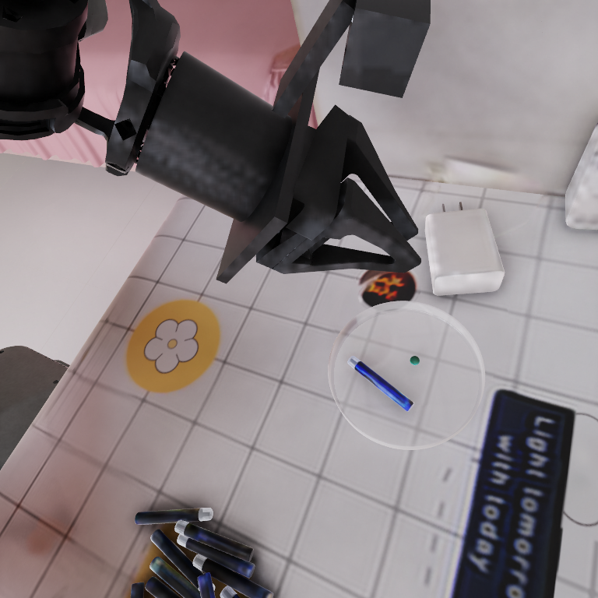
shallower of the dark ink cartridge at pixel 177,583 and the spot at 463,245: The dark ink cartridge at pixel 177,583
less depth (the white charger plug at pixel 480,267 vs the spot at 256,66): The white charger plug at pixel 480,267
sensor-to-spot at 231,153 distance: 0.17 m
